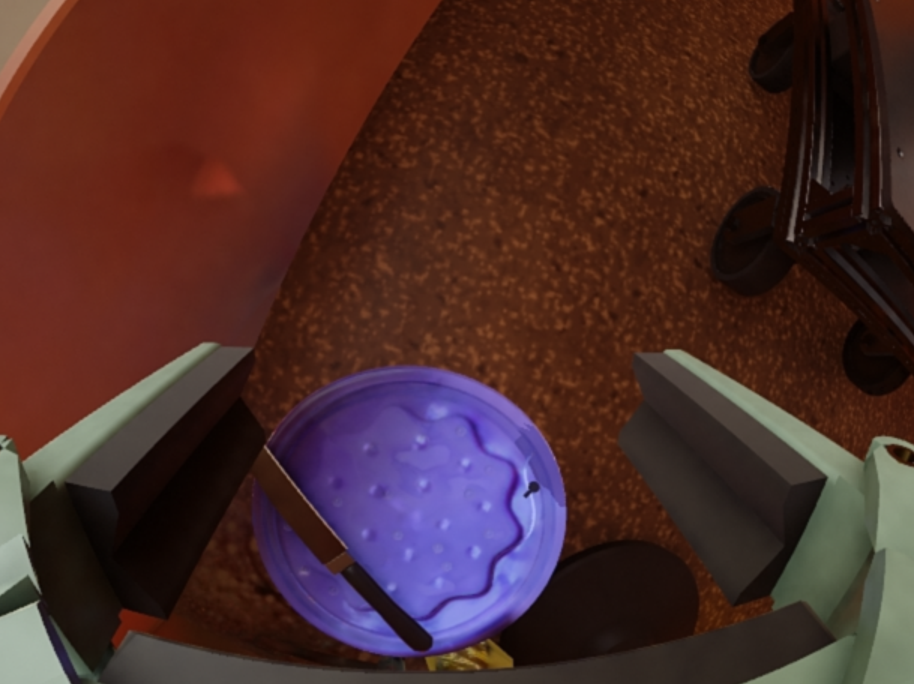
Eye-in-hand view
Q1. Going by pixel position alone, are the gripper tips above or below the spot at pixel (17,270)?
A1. below

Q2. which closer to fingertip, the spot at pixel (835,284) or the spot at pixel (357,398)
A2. spot at pixel (357,398)

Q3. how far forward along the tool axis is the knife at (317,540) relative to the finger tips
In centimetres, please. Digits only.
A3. 14.1

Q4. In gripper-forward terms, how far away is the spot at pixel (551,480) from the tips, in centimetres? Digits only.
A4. 16.5

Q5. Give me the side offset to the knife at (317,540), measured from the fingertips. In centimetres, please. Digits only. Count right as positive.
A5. -8.2

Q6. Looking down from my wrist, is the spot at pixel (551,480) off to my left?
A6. no

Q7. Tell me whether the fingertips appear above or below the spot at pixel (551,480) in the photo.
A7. above

